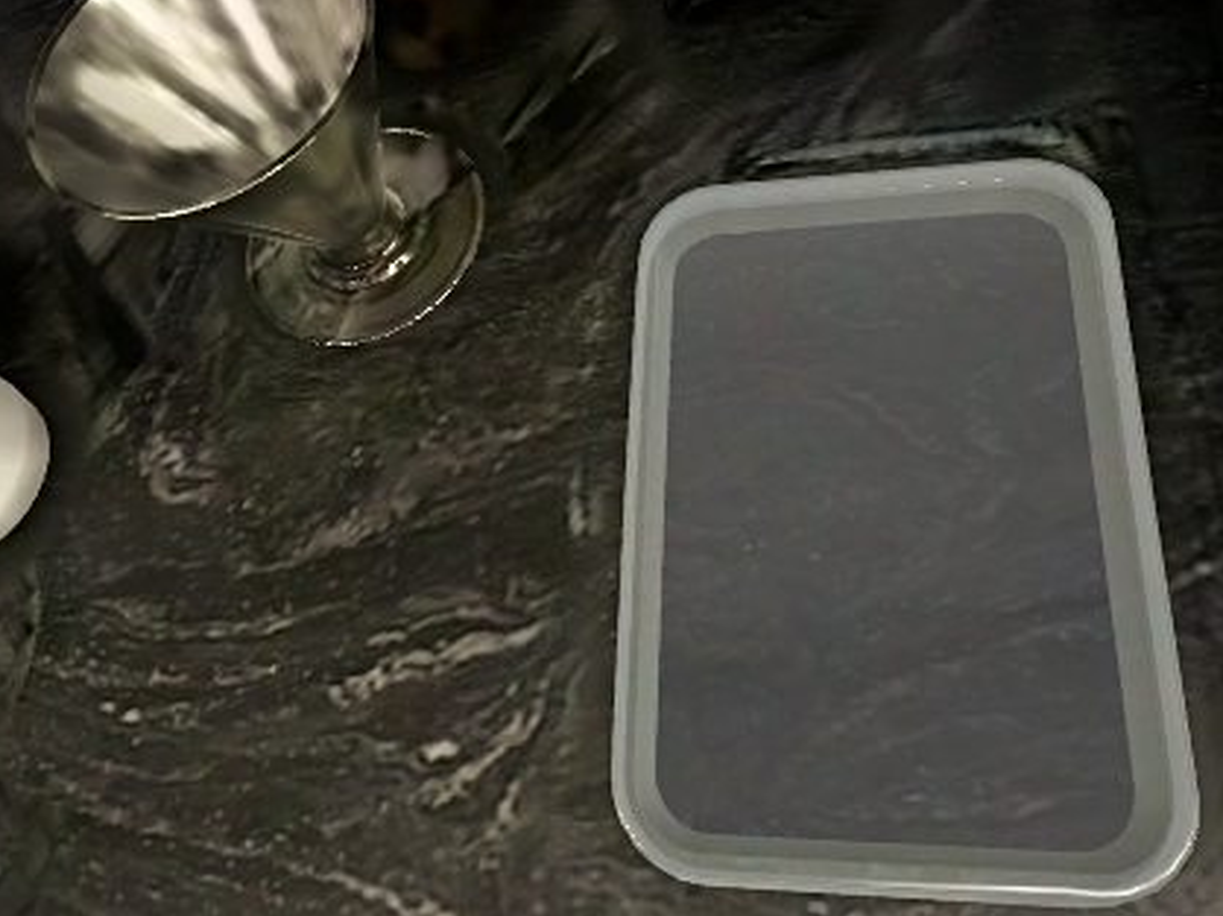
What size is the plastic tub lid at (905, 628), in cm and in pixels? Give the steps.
Real size ≈ 21.6 cm
Endpoints: (905, 170), (905, 897)
Size in pixels = 897 - 170 = 727 px
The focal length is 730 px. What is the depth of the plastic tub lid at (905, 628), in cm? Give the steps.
Distance from the camera = focal length * real size / size in pixels = 730 * 21.6 / 727 = 21.7 cm
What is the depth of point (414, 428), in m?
0.26
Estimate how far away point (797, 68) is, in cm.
27.8
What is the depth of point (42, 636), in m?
0.26
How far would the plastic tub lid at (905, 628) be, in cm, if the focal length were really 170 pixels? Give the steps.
Distance from the camera = focal length * real size / size in pixels = 170 * 21.6 / 727 = 5.1 cm
